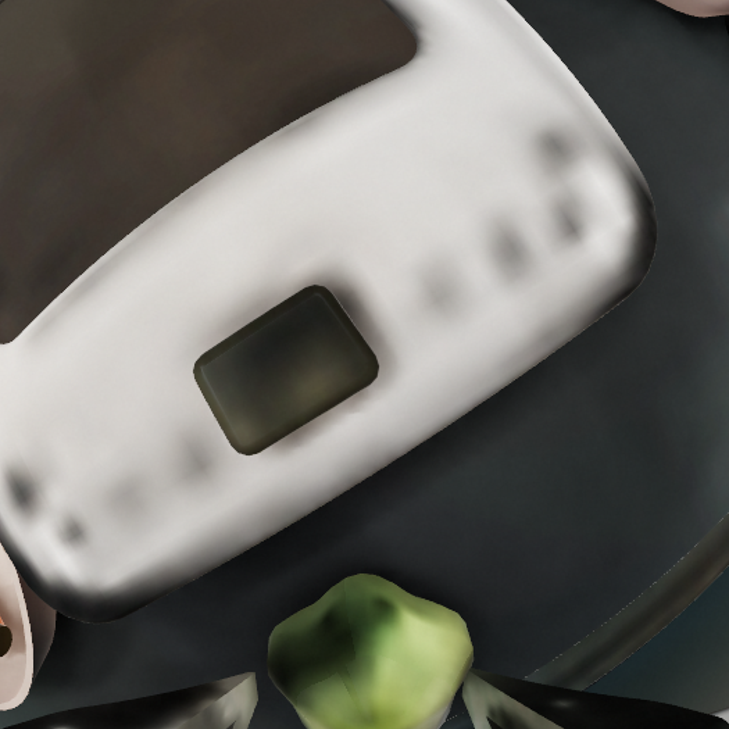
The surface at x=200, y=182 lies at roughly 6.9 centimetres from the camera.
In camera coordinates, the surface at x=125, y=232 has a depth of 7.0 centimetres.
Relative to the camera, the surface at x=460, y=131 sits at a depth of 7.0 centimetres.
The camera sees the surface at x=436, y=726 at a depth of 8.5 centimetres.
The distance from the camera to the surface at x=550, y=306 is 7.0 centimetres.
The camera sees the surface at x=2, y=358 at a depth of 6.7 centimetres.
